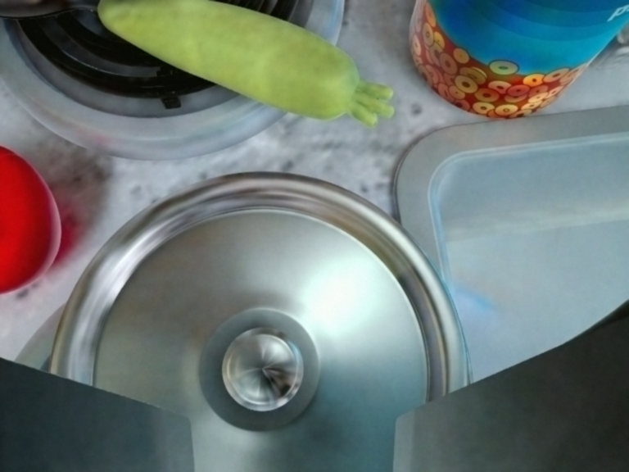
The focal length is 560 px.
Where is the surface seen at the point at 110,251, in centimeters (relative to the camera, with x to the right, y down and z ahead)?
(-4.9, 0.4, 13.5)

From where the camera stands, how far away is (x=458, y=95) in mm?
194

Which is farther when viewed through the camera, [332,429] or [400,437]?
[332,429]

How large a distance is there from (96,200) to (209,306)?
0.082 m

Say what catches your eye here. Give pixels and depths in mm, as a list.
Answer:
- green toy (271, 54): 168 mm

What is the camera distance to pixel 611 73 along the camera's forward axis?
0.206 m

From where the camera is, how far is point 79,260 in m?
0.186

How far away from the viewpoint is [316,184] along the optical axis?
0.460 ft

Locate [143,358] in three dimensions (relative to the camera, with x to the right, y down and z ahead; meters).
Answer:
(-0.040, 0.029, 0.131)

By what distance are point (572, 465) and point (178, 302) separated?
0.365 ft

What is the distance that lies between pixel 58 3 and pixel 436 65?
0.416 feet

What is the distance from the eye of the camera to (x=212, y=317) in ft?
0.434

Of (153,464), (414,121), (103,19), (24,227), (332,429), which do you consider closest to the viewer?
(153,464)

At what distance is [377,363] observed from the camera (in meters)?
0.132

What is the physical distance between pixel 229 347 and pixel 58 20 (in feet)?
0.444

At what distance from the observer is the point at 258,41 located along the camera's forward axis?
6.68 inches

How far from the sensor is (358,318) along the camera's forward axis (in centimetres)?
13.4

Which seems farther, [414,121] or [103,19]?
[414,121]
